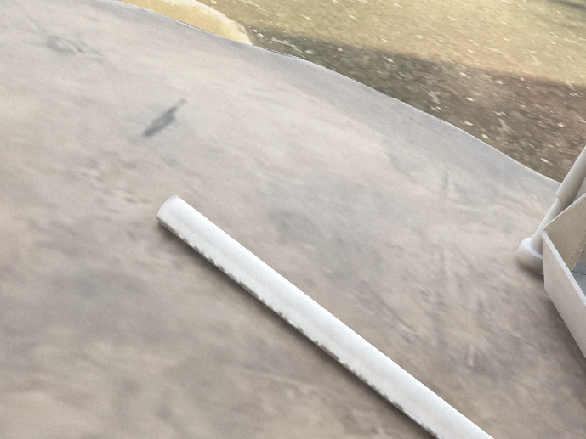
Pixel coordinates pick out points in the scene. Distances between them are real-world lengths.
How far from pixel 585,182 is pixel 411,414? around 19.6 cm
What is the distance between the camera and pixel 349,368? around 55.0 cm
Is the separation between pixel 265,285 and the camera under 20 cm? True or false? false
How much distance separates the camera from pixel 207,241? around 57.1 cm
